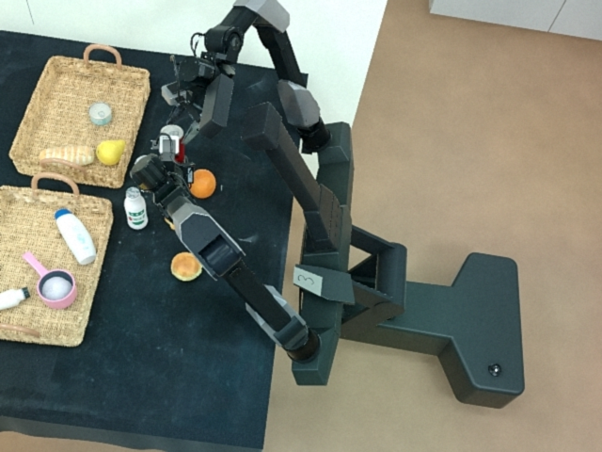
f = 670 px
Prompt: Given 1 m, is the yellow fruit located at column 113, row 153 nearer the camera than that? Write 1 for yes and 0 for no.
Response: 0

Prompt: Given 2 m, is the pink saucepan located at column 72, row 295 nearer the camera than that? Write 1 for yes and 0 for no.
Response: 1

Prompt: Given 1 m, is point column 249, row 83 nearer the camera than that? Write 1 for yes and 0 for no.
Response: 0

